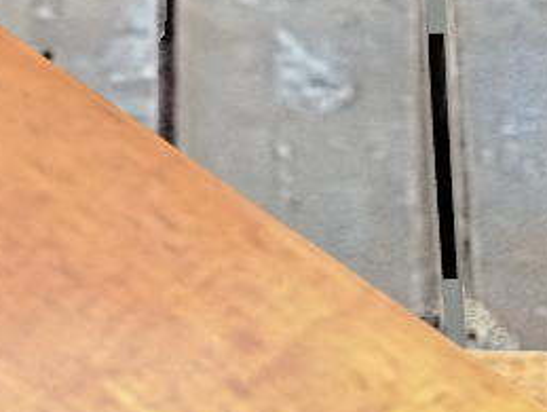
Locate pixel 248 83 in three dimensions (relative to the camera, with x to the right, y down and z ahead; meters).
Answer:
(-0.007, -0.034, 1.021)

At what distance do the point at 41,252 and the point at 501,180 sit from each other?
0.137 meters

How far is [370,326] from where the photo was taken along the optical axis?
0.917 meters

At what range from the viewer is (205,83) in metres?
1.021

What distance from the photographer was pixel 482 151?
3.294 feet

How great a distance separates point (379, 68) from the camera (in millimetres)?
1024

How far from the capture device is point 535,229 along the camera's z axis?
98.7cm

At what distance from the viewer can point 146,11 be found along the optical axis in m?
1.038

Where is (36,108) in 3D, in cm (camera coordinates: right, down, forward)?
(-6.1, -2.5, 96.1)

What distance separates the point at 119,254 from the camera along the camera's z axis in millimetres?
932

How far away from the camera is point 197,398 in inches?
35.64

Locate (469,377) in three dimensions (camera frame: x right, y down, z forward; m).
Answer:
(0.048, 0.042, 0.908)

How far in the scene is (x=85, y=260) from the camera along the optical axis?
93.1 centimetres
